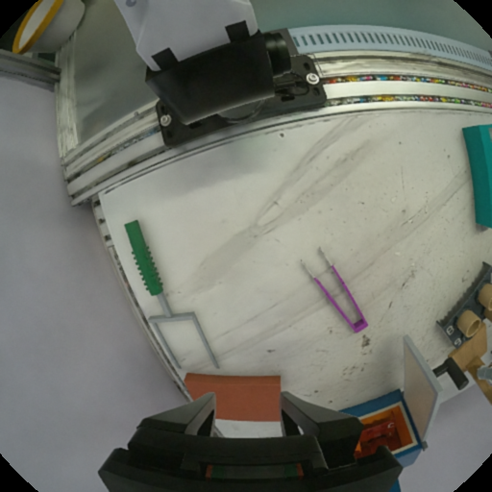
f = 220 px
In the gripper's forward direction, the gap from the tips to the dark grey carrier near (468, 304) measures 9 centimetres.
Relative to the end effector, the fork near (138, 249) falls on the left.
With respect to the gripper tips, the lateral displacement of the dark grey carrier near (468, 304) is 37 centimetres to the right.
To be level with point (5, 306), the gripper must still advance 1 centimetre.
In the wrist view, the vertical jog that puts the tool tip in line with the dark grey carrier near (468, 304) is 2 centimetres up.
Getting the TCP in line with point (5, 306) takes 29 centimetres to the left and 4 centimetres up.
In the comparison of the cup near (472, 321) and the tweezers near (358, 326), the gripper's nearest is the tweezers.
